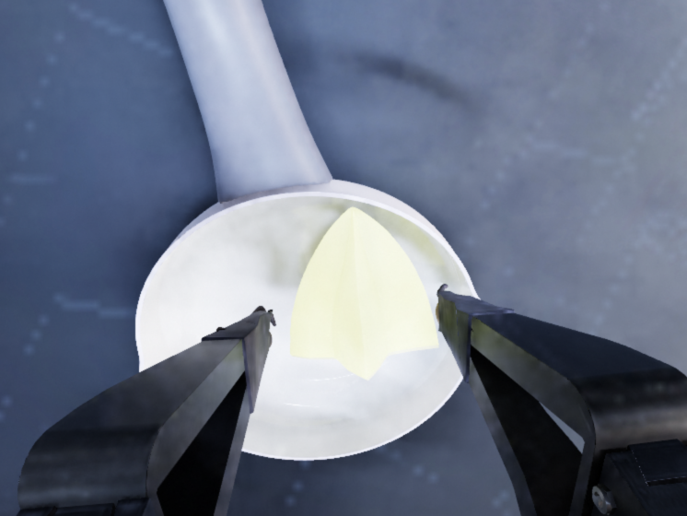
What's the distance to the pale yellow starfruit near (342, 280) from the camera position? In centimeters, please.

13.8 centimeters

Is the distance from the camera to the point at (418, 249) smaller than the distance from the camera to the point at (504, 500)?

yes

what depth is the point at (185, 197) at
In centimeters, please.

15.3 centimeters

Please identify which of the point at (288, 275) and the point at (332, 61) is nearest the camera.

the point at (332, 61)

